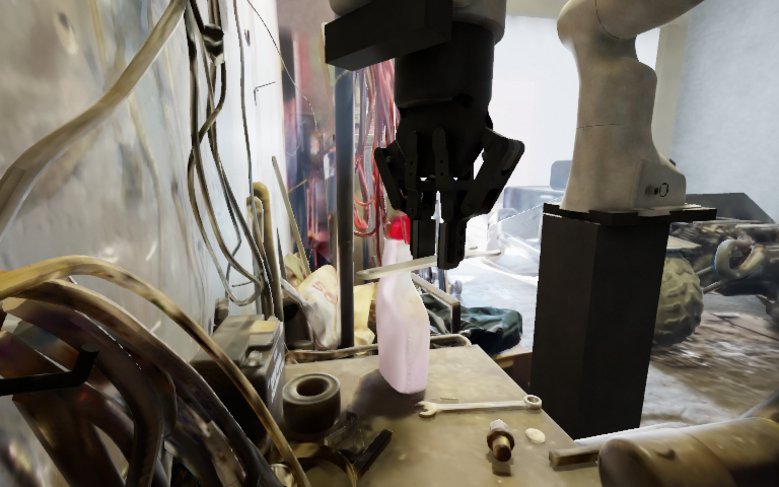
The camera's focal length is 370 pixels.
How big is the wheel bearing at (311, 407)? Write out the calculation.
Physical span: about 6.9 cm
Opposite edges: (311, 373), (311, 433)
Span in the image = 433 - 373 = 60 px
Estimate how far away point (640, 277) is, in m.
0.612
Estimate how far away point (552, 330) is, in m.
0.698
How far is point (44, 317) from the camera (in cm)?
13.5
